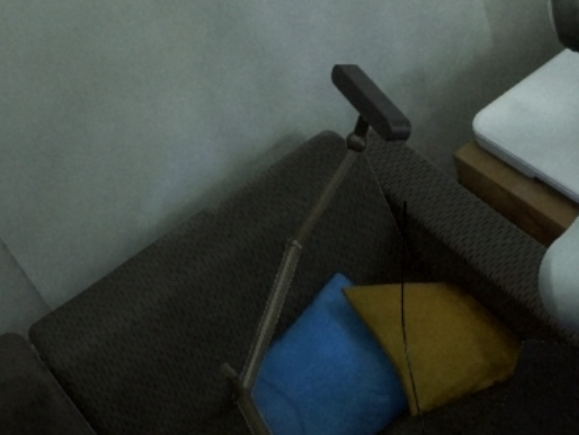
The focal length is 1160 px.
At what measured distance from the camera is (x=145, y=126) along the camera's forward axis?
202.0cm

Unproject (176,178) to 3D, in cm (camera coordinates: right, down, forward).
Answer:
(-20.3, -7.0, 210.7)

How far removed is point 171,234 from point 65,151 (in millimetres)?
241

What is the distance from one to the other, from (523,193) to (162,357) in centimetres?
68.6

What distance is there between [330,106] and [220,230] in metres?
0.359

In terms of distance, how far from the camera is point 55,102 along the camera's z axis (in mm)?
1908

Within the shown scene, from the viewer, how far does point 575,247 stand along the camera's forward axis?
45.75 inches

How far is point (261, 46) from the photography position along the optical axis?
2.071m

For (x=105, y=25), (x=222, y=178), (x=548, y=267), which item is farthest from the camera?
(x=222, y=178)

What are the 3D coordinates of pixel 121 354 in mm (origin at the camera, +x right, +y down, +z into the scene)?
(-282, 230, 1965)

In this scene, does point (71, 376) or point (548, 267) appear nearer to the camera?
point (548, 267)

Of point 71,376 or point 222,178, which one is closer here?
point 71,376

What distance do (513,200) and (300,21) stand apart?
498 millimetres

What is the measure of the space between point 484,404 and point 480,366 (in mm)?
76

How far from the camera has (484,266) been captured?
1.947 metres

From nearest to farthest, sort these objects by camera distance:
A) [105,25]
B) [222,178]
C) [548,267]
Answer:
[548,267] → [105,25] → [222,178]

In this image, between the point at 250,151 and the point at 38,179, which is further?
the point at 250,151

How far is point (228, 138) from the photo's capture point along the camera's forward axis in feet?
6.979

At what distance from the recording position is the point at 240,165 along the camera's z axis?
2172 mm

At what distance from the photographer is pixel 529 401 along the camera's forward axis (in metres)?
1.588

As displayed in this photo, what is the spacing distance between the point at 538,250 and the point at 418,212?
249 mm

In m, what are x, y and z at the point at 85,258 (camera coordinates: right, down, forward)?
(-0.362, 0.073, 2.082)

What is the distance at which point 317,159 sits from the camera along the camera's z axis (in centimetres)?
208.9
